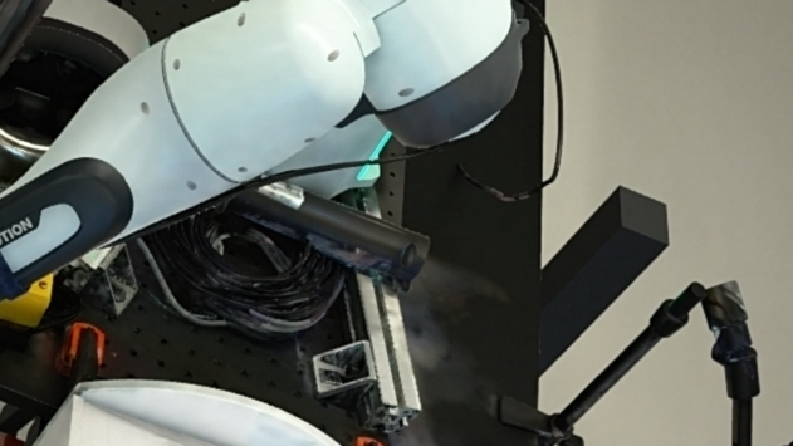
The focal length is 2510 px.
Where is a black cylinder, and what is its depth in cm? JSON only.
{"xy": [290, 212], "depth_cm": 216.2}
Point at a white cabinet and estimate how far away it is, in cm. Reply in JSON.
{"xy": [260, 421], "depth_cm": 191.1}
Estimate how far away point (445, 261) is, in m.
2.338
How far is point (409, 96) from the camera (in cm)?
168.6
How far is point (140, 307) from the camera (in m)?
2.118
